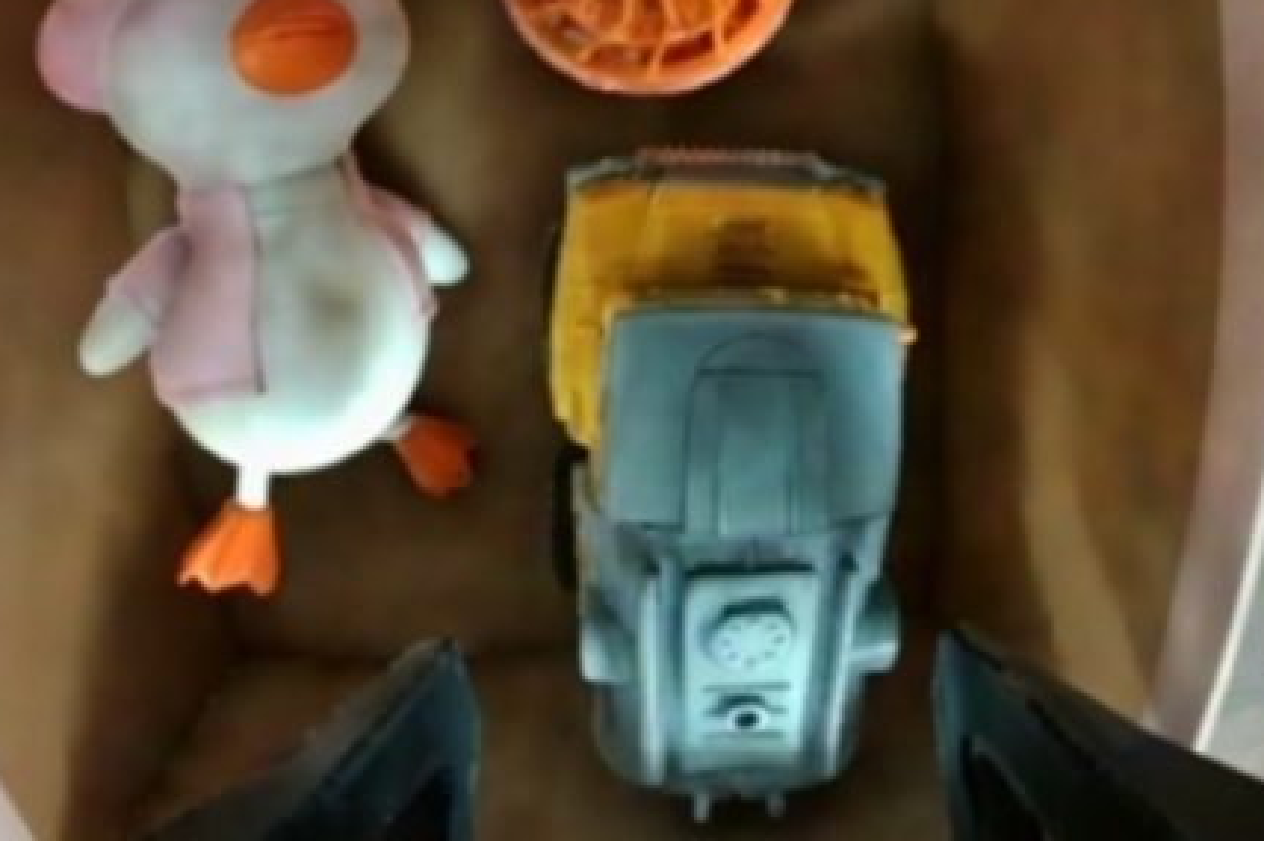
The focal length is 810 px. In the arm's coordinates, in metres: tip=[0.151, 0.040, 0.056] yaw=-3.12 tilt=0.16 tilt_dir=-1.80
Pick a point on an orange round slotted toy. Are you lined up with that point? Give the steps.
Orange round slotted toy: pixel (633, 10)
Spot straight below the gripper: (697, 631)
Offset right in the image ~ -0.005 m
Offset up in the image ~ 0.087 m
Image right, in the arm's axes = (cos(yaw), sin(yaw)) = (cos(-3.12), sin(-3.12)) = (-1.000, -0.022)
Image up, in the arm's axes = (-sin(yaw), cos(yaw)) = (0.022, -1.000)
Move = offset right * image right + offset up * image up = -0.005 * (-1.000, -0.022) + 0.087 * (0.022, -1.000) = (0.007, -0.087) m
New position = tip + move = (0.151, 0.040) + (0.007, -0.087) = (0.158, -0.047) m
Distance to move = sqrt(0.007**2 + (-0.087)**2) = 0.087 m
Lined up (within 0.02 m)? 0.087 >= 0.02, so no
